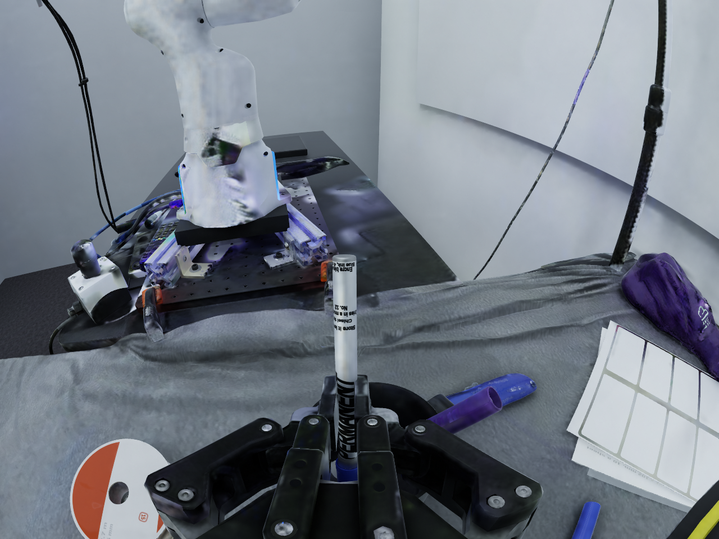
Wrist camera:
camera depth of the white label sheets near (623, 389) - 28.4 centimeters
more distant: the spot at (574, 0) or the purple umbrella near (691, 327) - The spot at (574, 0)
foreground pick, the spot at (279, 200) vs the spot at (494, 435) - The spot at (494, 435)
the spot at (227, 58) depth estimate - 34.7 centimeters
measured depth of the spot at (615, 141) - 50.6 centimeters
